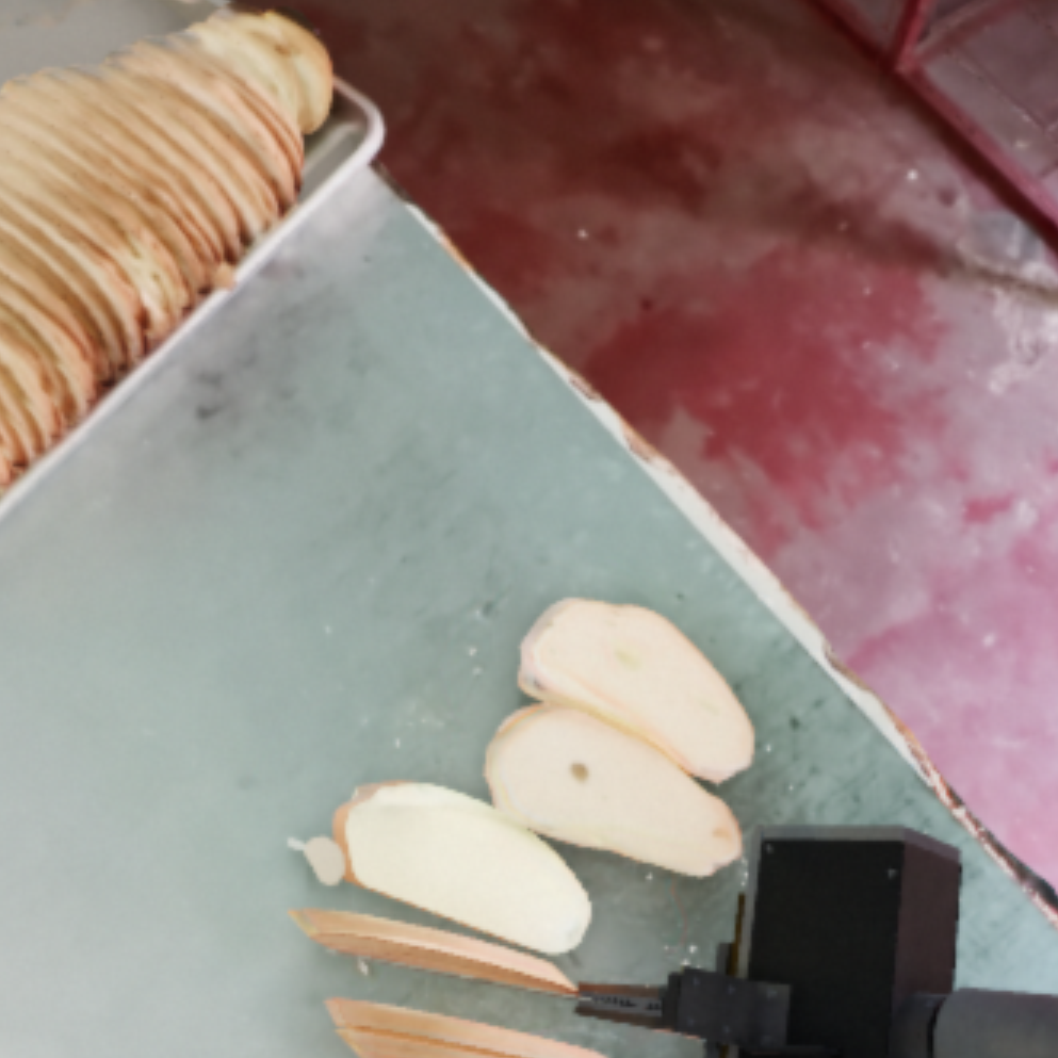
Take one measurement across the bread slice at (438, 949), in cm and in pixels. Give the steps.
Physical span ≈ 12.9 cm
Opposite edges: (297, 923), (562, 972)
Span in the image = √((562 - 297)² + (972 - 923)²) = 269 px
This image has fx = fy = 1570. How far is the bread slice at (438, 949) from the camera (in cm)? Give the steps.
Distance = focal length · physical span / span in the image = 1570 · 12.9 / 269 = 75.3 cm
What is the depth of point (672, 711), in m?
0.80
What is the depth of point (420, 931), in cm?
73.5
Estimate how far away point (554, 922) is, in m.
0.78
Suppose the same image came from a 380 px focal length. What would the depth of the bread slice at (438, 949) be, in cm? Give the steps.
Distance = focal length · physical span / span in the image = 380 · 12.9 / 269 = 18.2 cm
